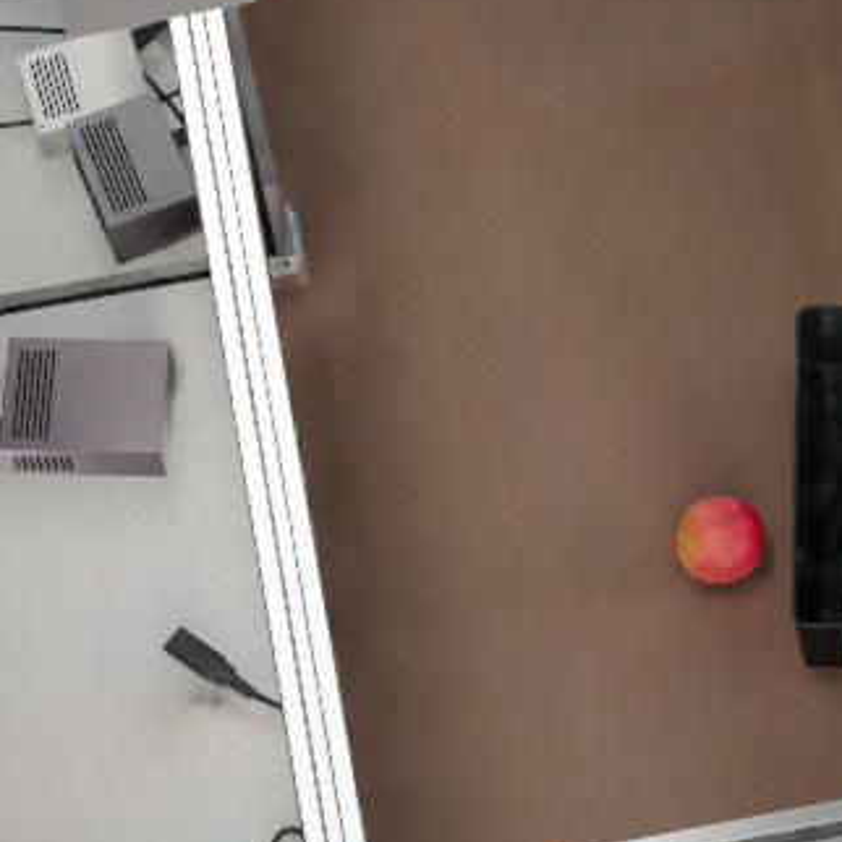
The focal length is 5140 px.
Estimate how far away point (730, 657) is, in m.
4.65
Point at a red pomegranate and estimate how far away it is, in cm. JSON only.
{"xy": [736, 537], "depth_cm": 463.3}
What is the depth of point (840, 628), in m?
4.55
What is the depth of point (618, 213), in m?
4.87
